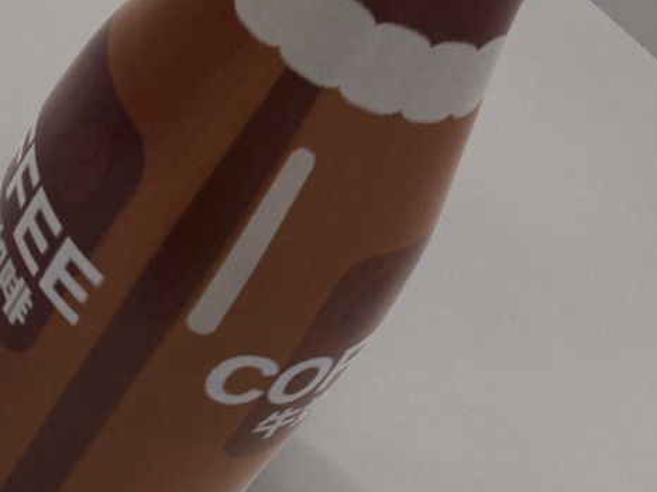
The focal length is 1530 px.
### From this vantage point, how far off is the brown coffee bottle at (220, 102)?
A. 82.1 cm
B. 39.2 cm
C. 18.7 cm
C.

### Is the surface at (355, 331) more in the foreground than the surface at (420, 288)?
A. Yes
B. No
A.

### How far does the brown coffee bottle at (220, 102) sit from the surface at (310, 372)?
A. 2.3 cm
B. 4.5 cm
B.

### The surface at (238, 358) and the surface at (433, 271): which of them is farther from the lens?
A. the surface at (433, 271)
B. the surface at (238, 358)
A.

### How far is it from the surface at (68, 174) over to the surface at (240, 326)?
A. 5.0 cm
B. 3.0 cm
B.

